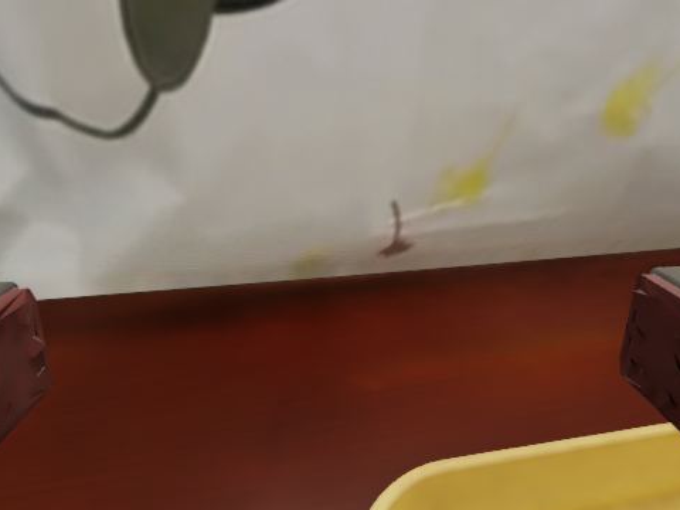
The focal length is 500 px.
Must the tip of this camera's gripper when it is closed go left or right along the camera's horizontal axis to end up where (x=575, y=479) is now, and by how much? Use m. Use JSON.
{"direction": "right", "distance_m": 0.111}

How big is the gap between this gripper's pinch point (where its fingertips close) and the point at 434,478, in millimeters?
164

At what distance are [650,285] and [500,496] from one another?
0.636 ft

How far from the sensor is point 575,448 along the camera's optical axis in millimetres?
222

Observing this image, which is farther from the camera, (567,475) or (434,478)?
(567,475)

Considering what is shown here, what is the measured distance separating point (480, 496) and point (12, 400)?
0.694 feet

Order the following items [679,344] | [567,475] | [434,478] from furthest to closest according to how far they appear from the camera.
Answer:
[567,475] → [434,478] → [679,344]

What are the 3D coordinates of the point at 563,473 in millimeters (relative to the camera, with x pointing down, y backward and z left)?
(100, -230, -103)

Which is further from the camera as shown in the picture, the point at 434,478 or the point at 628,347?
the point at 434,478

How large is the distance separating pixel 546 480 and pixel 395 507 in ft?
0.253

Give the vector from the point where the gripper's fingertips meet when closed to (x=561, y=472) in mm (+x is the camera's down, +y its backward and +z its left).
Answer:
(88, -154, -102)

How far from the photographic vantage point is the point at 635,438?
228 millimetres

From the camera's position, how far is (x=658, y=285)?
68 mm

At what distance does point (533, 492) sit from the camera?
0.763 feet

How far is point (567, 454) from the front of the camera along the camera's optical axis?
0.731 ft

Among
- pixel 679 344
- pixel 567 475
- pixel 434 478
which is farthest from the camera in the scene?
pixel 567 475

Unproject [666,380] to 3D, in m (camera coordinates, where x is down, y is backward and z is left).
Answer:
(0.016, -0.066, -0.043)

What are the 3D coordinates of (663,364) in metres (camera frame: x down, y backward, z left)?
(0.014, -0.066, -0.043)

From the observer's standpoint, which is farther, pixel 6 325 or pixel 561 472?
pixel 561 472

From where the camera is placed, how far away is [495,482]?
0.222 m

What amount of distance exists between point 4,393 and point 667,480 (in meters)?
0.297

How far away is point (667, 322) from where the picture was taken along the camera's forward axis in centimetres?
6.6

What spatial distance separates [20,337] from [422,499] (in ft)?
0.625

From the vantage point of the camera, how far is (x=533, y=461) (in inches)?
8.67

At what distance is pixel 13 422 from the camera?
6.7 cm
